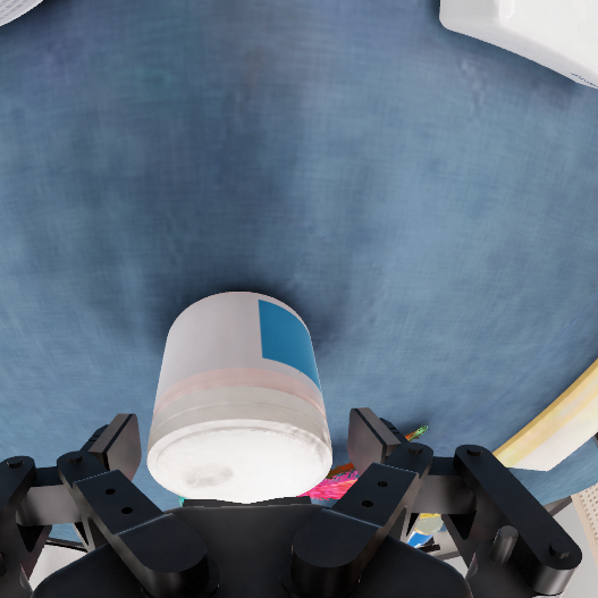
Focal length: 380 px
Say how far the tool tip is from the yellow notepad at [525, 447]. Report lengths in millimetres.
Roughly 291 mm.
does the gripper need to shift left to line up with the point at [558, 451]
No.
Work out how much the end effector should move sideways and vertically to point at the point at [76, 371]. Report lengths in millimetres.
Left: 93 mm; up: 11 mm.
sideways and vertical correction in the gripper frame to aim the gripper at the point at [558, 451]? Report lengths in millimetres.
Right: 333 mm; down: 104 mm.
